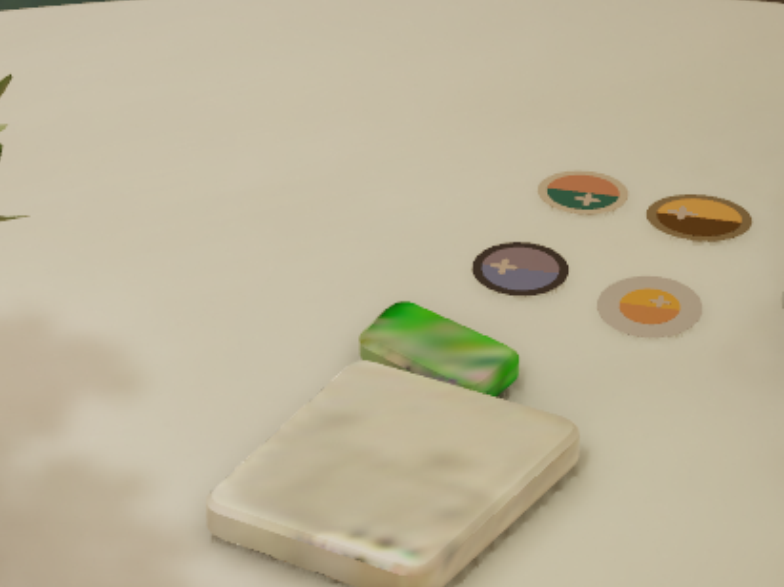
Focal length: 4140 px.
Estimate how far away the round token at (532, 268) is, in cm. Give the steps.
Real size: about 5.1 cm
Edge pixels: (473, 268), (568, 268)
Size in the image = 568 - 473 = 95 px
Distance from the camera = focal length * real size / size in the image = 4140 * 5.1 / 95 = 222.3 cm
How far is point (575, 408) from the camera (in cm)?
213.5
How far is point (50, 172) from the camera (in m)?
2.318
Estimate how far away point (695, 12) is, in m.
2.420
